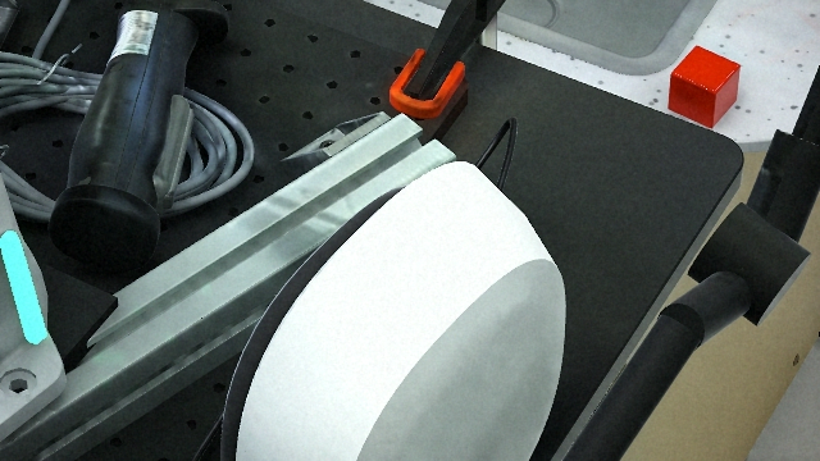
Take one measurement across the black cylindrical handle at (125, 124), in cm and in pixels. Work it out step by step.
Physical span ~ 5.1 cm
Endpoints: (87, 112), (186, 144)
Apparent span = sqrt((186 - 87)**2 + (144 - 112)**2) = 104 px
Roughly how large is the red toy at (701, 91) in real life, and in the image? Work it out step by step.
Physical span ~ 4.0 cm
Endpoints: (689, 119), (718, 55)
Apparent span = sqrt((718 - 689)**2 + (119 - 55)**2) = 70 px
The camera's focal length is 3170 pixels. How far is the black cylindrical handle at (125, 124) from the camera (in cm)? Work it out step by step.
Distance = focal length * physical span / apparent span = 3170 * 5.1 / 104 = 155.5 cm
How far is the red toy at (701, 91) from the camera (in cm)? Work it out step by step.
Distance = focal length * physical span / apparent span = 3170 * 4.0 / 70 = 181.1 cm
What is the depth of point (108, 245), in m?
1.50
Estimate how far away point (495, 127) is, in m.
1.61
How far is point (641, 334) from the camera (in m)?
1.53
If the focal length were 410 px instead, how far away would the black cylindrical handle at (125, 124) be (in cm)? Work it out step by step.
Distance = focal length * physical span / apparent span = 410 * 5.1 / 104 = 20.1 cm
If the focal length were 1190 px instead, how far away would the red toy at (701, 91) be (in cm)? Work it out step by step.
Distance = focal length * physical span / apparent span = 1190 * 4.0 / 70 = 68.0 cm
